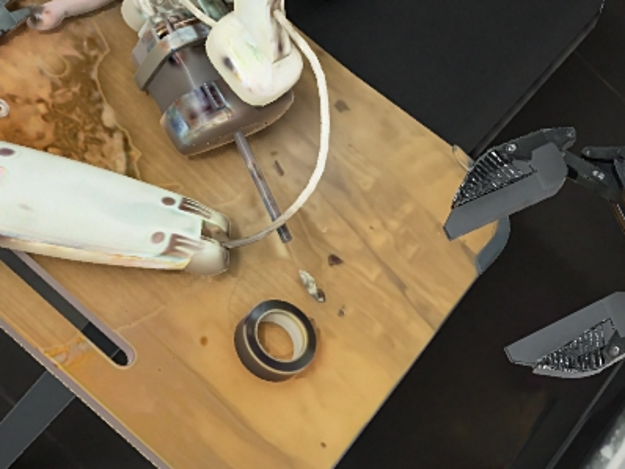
**Guess how far the motor assembly near (239, 91) is from the lens.
(a) 0.38 m
(b) 1.20 m
(c) 0.21 m
(d) 0.67 m**
b

**Less than 0.7 m from the camera: is that where the point at (338, 52) is?
(a) Yes
(b) No**
b

**I'm trying to figure out if the point at (608, 49) or the point at (51, 179) is closer to the camera. Which?
(a) the point at (51, 179)
(b) the point at (608, 49)**
a

**How far does the camera sit from the tape roll near (272, 312)?
(a) 3.65 m
(b) 0.70 m
(c) 1.22 m
(d) 2.11 m**
c

